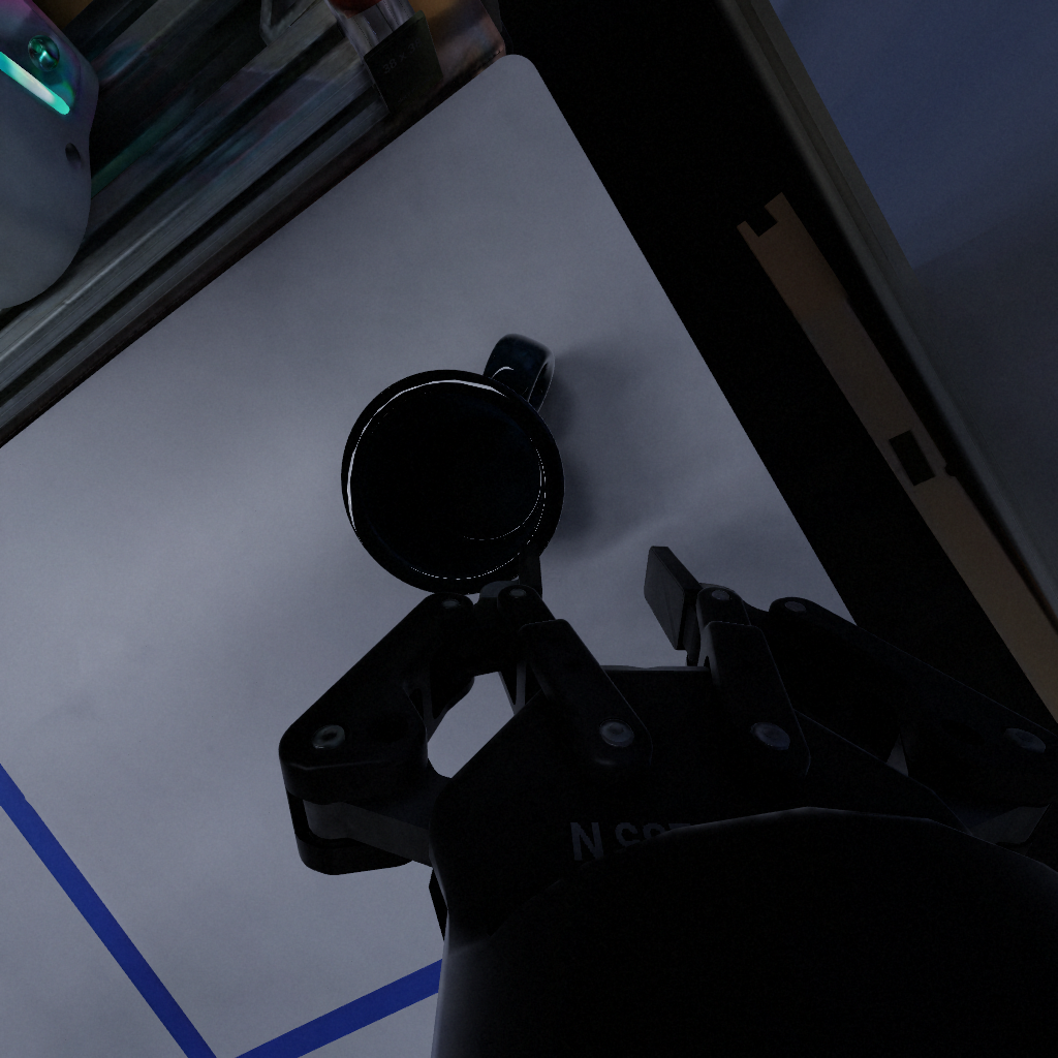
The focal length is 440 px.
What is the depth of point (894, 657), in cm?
10.0
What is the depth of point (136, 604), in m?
0.322
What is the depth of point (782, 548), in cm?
28.5
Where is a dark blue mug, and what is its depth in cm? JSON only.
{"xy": [441, 522], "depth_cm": 28.4}
